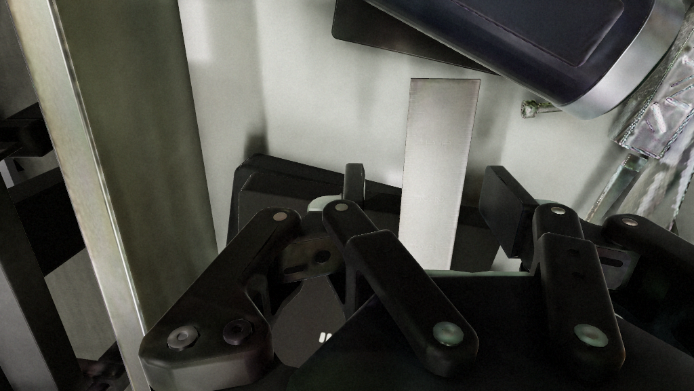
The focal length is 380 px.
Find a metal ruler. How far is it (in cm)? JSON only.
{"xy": [430, 187], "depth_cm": 16.2}
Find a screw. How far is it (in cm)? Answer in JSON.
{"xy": [526, 112], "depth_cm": 17.3}
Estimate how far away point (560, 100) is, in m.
0.138
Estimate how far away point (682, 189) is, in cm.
15.7
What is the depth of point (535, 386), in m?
0.065
